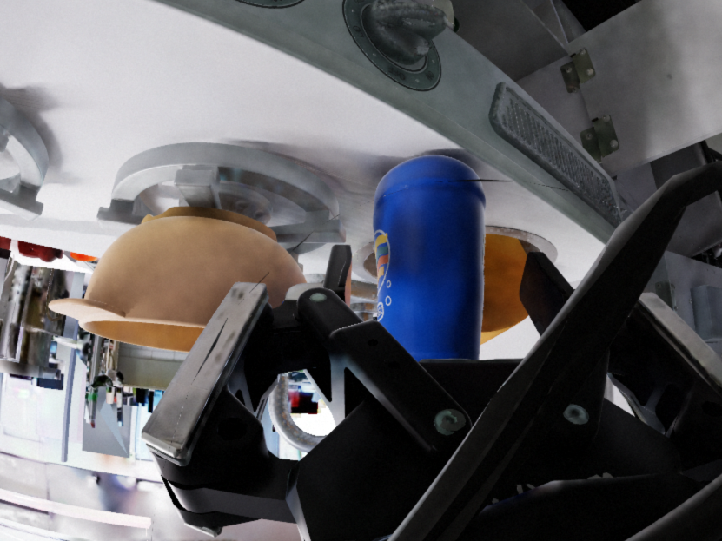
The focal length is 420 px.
estimated depth of the spot at pixel [674, 460] = 64mm.
estimated depth of the spot at pixel [295, 13] = 134mm.
estimated depth of the cabinet door at [672, 75] = 287mm.
estimated depth of the oven knob at [409, 43] = 158mm.
estimated depth of the spot at pixel [42, 47] = 102mm.
estimated depth of the spot at pixel [445, 85] = 184mm.
range to the spot at pixel [64, 85] = 123mm.
